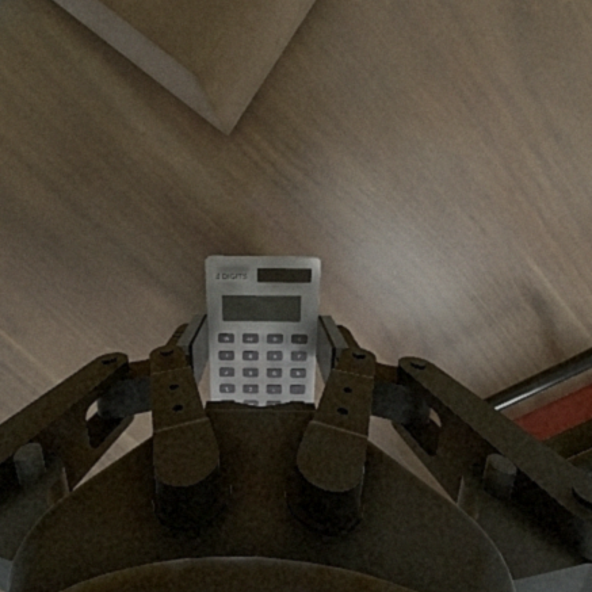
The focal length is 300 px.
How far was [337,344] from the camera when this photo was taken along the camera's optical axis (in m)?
0.124

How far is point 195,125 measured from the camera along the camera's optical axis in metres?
0.155

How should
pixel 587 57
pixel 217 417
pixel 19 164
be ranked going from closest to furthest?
pixel 217 417, pixel 19 164, pixel 587 57

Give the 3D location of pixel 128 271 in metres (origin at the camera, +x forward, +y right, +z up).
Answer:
(0.177, -0.109, 0.017)

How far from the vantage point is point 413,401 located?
10.9 cm

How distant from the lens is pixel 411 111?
0.552 feet

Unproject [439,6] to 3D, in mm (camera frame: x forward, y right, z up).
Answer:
(154, 69, 148)

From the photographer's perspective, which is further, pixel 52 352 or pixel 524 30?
pixel 52 352

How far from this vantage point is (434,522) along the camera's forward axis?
0.061 metres

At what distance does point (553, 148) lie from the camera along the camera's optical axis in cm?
18.4

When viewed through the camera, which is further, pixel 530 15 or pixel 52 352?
pixel 52 352

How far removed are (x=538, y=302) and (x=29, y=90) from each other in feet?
1.071

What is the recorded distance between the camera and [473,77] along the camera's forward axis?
0.548 feet

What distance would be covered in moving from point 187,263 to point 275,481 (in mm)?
145

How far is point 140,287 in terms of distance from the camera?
0.594 ft

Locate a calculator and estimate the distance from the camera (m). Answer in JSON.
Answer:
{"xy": [243, 339], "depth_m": 0.149}

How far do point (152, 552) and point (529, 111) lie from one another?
0.788 feet

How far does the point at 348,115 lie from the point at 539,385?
16.6 centimetres
